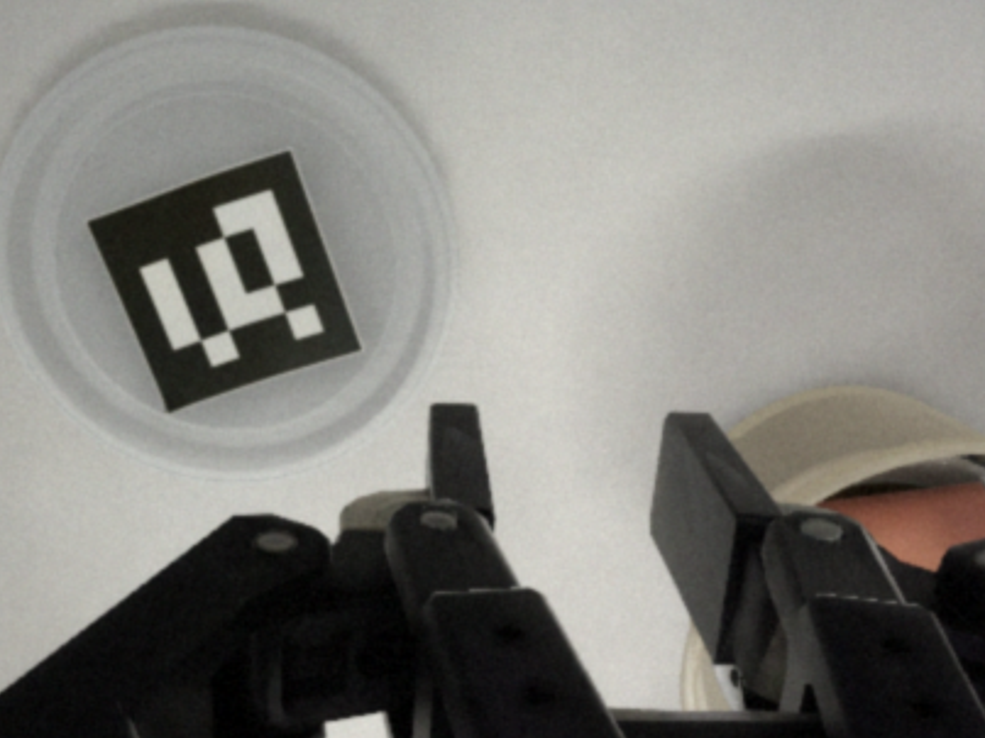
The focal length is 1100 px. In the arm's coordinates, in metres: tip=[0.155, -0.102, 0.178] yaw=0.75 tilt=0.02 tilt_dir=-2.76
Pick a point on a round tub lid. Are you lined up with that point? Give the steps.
Round tub lid: pixel (157, 182)
Going straight down, the gripper lands at: (502, 268)
Error right in the image: about -0.089 m
Error up in the image: about 0.020 m
Image right, in the arm's axes = (cos(yaw), sin(yaw)) = (cos(0.75), sin(0.75)) = (0.732, 0.682)
Image up, in the arm's axes = (-sin(yaw), cos(yaw)) = (-0.682, 0.732)
Move = error right * image right + error up * image up = -0.089 * (0.732, 0.682) + 0.020 * (-0.682, 0.732) = (-0.079, -0.046) m
New position = tip + move = (0.155, -0.102) + (-0.079, -0.046) = (0.076, -0.148) m
Distance to move = sqrt((-0.079)^2 + (-0.046)^2) = 0.091 m
Lined up (within 0.02 m)? 0.091 >= 0.02, so no
